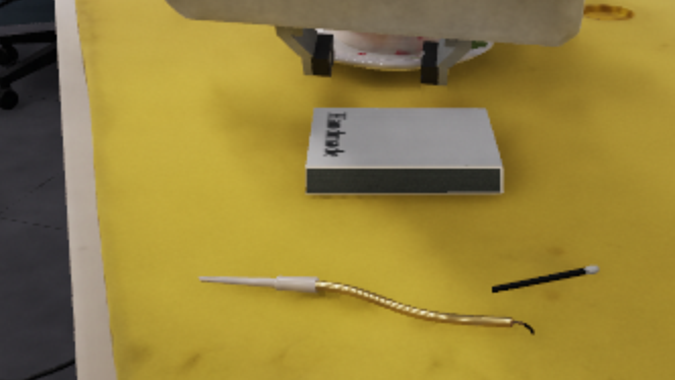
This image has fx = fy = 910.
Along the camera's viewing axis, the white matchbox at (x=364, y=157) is 0.40 meters out.
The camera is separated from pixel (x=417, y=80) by 0.52 meters.
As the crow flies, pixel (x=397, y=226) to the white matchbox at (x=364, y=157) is 0.04 meters.
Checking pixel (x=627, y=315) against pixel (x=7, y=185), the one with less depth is pixel (x=627, y=315).
